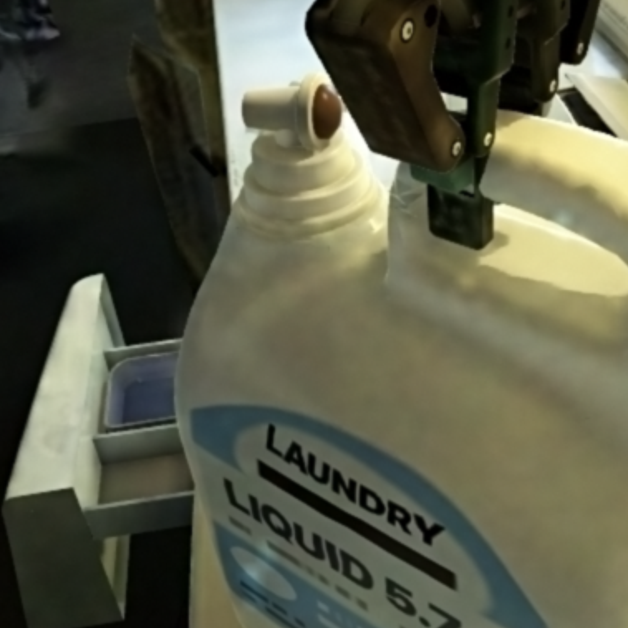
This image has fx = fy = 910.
(1) Compare the depth of the detergent drawer located at 95,438 and pixel 537,14; which is closer to the camera? Reply in plain English.
Solution: The nearer one is pixel 537,14.
(2) Is pixel 479,617 nearer than 0.1 metres to the camera or not? Reply YES or NO.
Solution: NO.
(3) Between pixel 312,307 and the detergent drawer located at 95,438, how far is it? A rough figure will do. Reply in plain English.
Solution: About 0.38 metres apart.
(4) Tell me the distance from the camera to the large white detergent jug located at 511,577. A rough figure will do. Reply in plain English.
Solution: 0.28 metres, roughly.
(5) Compute the depth of pixel 312,307 in camera coordinates. A rough figure will do. Reply in plain English.
Solution: Maybe 0.34 metres.
(6) Is pixel 438,625 at less than 0.7 metres from the camera? Reply YES or NO.
Solution: YES.
